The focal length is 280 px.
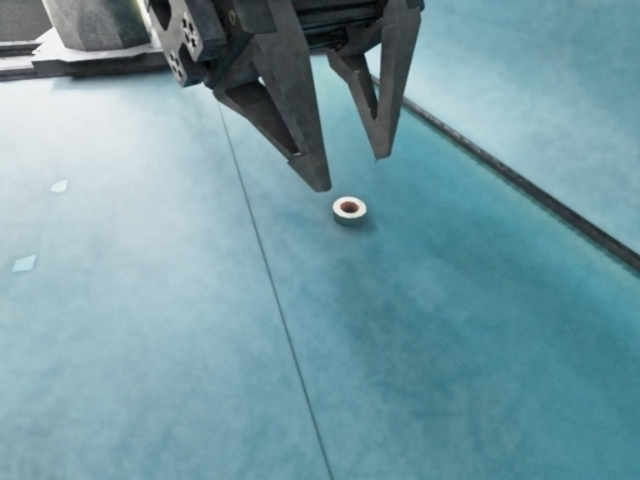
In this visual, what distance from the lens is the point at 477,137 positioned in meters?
0.27

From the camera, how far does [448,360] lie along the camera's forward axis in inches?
5.93

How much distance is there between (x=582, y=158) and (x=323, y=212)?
0.20m

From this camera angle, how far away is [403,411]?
0.13 meters

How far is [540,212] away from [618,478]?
0.18 m

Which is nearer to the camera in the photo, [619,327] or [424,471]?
[424,471]

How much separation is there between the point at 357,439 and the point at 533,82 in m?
0.30

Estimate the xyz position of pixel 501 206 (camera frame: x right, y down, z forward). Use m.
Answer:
(0.154, -0.029, 0.241)

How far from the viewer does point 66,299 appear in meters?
0.17

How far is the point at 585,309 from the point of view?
0.17 m

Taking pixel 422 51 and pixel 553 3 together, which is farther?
pixel 422 51

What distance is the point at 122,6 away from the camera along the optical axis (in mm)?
424

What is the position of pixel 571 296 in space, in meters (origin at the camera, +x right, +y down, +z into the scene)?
(0.159, 0.035, 0.179)

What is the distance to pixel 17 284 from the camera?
7.13 inches

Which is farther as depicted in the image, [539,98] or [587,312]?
[539,98]

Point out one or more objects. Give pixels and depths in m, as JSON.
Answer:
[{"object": "thick silvery-white ring", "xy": [343, 217], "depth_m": 0.214}]

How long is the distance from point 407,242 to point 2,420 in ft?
0.78

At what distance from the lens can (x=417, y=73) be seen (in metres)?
0.35
